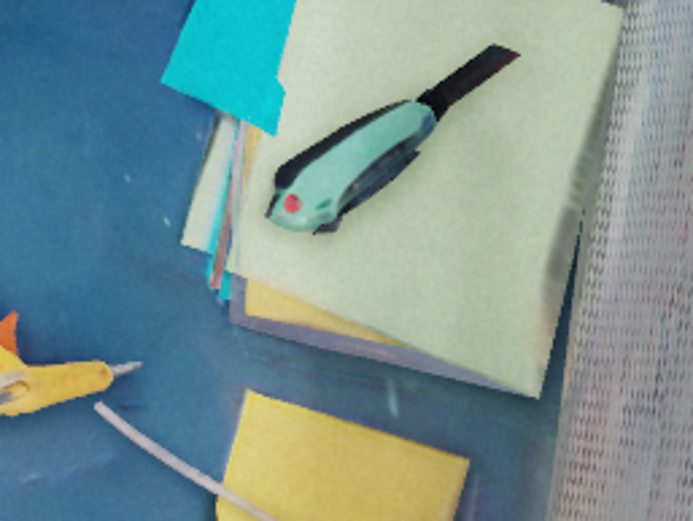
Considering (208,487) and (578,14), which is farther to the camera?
(578,14)

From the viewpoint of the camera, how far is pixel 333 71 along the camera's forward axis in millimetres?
2971

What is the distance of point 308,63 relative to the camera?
296.8cm

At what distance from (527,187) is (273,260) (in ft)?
0.628

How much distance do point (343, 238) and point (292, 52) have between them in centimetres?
13.6

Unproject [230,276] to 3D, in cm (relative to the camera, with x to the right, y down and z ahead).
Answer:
(-7.1, 1.0, 287.4)

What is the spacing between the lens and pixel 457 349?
2901mm

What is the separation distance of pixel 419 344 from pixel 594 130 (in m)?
0.215

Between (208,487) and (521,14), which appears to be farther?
(521,14)

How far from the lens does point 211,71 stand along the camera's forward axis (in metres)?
2.943

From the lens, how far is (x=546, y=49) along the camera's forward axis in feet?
9.964

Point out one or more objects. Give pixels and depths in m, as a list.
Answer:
- green paper sheet [527, 139]: 2.998 m
- yellow paper sheet [351, 516]: 2.819 m

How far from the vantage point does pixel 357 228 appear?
9.573 ft

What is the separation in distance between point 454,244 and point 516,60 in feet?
0.503

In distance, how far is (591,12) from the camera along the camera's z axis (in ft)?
10.040

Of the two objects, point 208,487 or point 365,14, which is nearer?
point 208,487

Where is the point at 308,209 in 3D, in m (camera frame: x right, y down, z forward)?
(-0.023, -0.032, 2.890)

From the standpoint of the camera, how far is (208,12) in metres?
2.966
